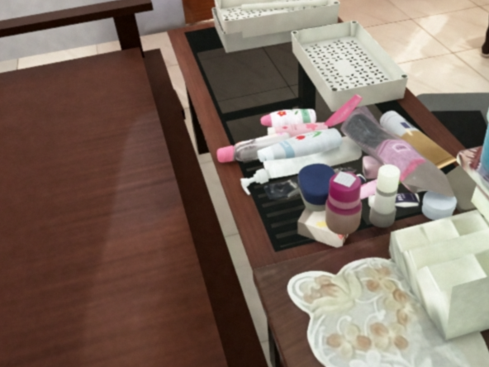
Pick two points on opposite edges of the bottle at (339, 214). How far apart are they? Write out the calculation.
Real size: about 5.8 cm
Edge pixels: (325, 214), (360, 216)
Apparent size = sqrt((360 - 325)^2 + (216 - 214)^2) = 35 px
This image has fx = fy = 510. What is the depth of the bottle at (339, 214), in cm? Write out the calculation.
Depth = focal length * real size / apparent size = 510 * 5.8 / 35 = 84.5 cm
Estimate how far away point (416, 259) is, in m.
0.76
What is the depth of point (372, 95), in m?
1.18
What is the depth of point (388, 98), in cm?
119.3
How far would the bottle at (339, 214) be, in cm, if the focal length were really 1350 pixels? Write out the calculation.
Depth = focal length * real size / apparent size = 1350 * 5.8 / 35 = 223.7 cm
